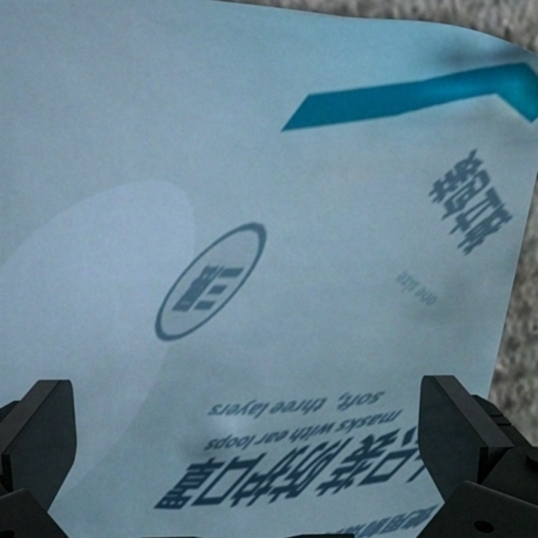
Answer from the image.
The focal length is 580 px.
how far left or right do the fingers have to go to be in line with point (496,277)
right by 3.3 in

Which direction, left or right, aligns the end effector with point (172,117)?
left

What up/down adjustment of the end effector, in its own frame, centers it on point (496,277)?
up by 0.8 in

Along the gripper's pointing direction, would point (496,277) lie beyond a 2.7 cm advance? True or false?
true

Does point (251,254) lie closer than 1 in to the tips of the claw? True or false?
false

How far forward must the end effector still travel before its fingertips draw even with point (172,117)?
about 1.6 in

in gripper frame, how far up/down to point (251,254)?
up by 1.2 in

